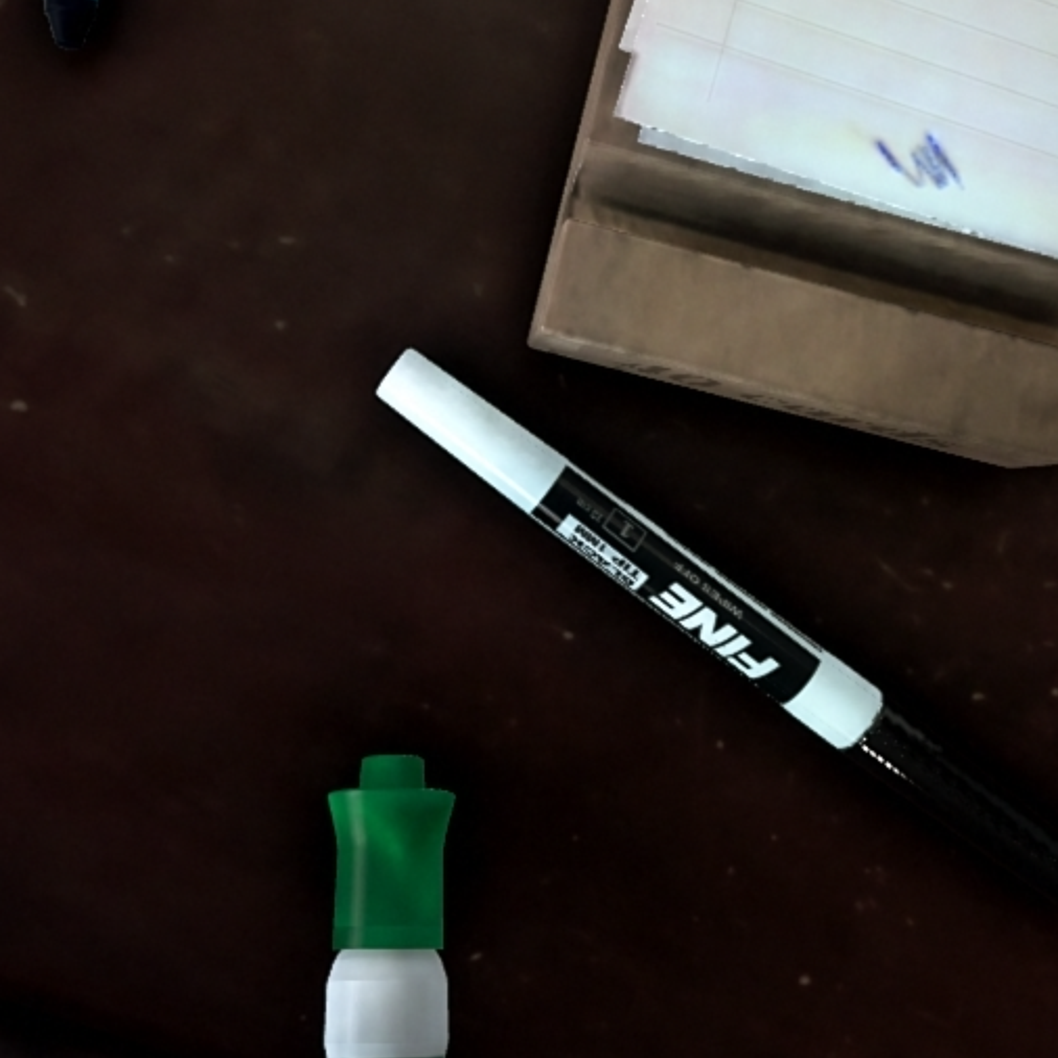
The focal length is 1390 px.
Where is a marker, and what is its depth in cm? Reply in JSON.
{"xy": [743, 647], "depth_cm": 20.7}
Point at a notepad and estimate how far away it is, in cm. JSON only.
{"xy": [785, 231], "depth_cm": 20.9}
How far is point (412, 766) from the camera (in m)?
0.201
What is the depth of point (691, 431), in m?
0.218
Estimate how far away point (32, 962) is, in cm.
20.6
